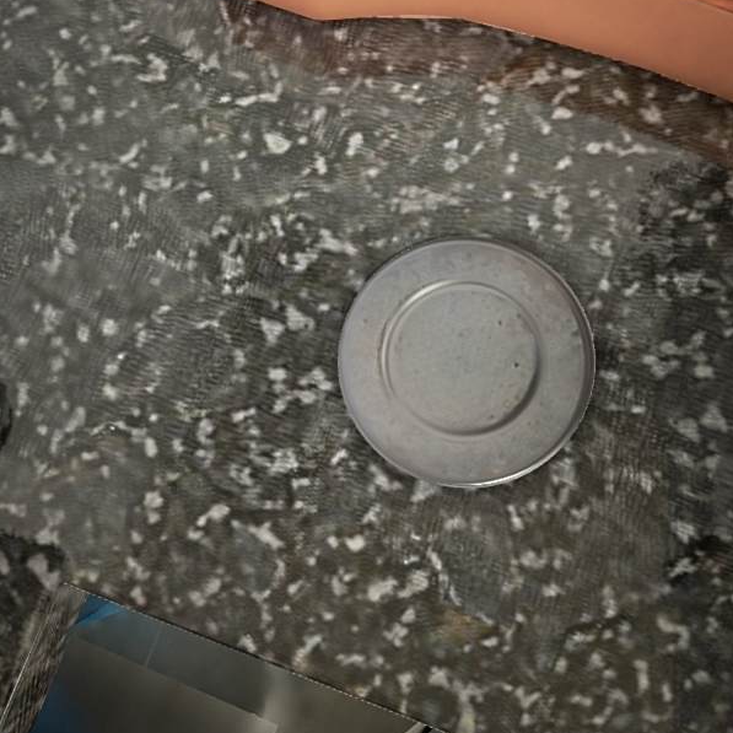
1. Can you tell me whether the surface at (x=278, y=237) or the surface at (x=93, y=700) is closer to the camera?
a: the surface at (x=93, y=700)
b: the surface at (x=278, y=237)
b
2. Estimate depth: the surface at (x=469, y=300).
a: 174 mm
b: 334 mm
c: 90 mm
d: 642 mm
b
3. Can you tell how far the medium grey burner cap @ (x=463, y=337) is from the camera?
a: 332 mm
b: 190 mm
a
4. Tell me if the surface at (x=20, y=496) is beyond 630 mm from the camera.
a: No
b: Yes
a
5. For this image, determine the depth of the surface at (x=91, y=255).
a: 198 mm
b: 62 mm
c: 111 mm
d: 355 mm
d
6. How far from the camera would you say the surface at (x=610, y=263) is?
a: 77 mm
b: 205 mm
c: 125 mm
d: 335 mm
d
